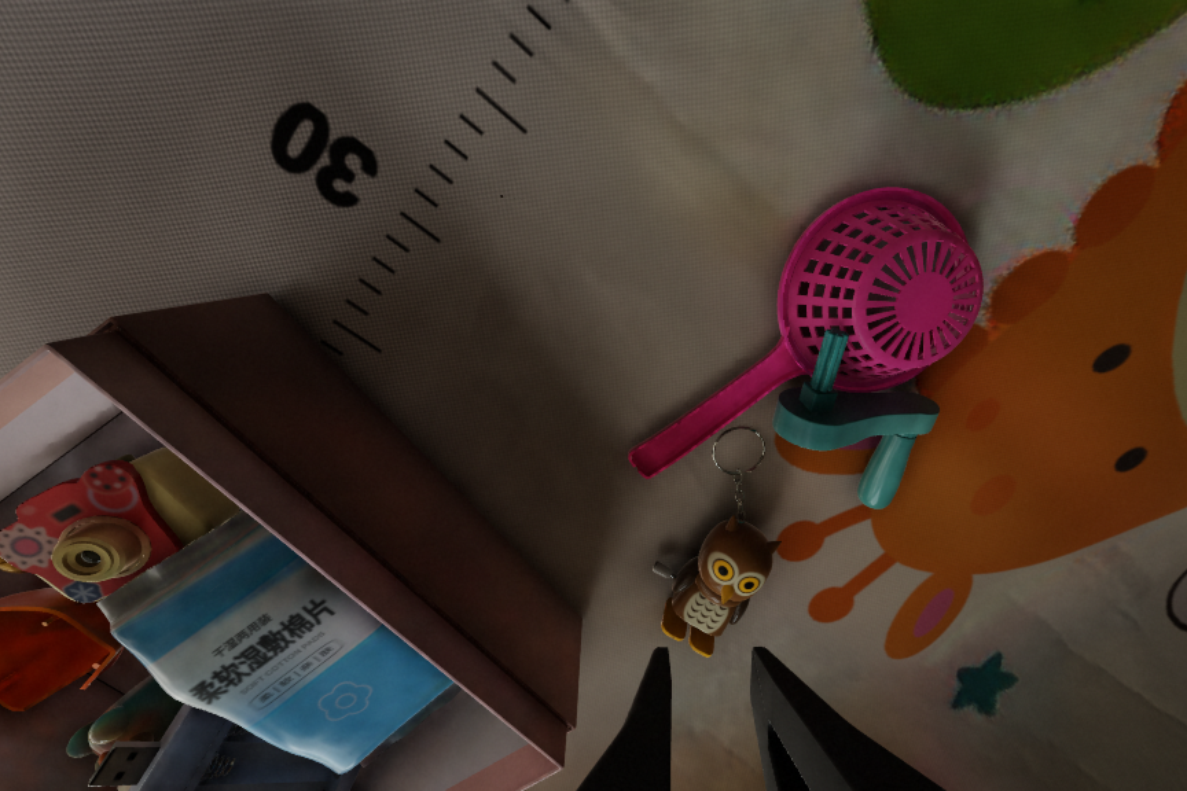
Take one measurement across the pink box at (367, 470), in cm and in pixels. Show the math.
Real size ≈ 19.8 cm
Endpoints: (170, 307), (581, 648)
Apparent size = √((581 - 170)² + (648 - 307)²) = 534 px
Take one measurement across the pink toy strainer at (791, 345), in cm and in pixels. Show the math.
Real size ≈ 15.2 cm
Endpoints: (628, 458), (962, 229)
Apparent size = √((962 - 628)² + (458 - 229)²) = 405 px
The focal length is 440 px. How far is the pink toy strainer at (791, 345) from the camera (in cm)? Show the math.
Depth = focal length × real size / apparent size = 440 × 15.2 / 405 = 16.5 cm
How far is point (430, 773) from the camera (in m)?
0.195
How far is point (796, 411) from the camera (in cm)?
16.8
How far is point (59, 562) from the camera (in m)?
0.147
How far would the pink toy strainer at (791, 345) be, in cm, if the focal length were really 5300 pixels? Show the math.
Depth = focal length × real size / apparent size = 5300 × 15.2 / 405 = 198.9 cm
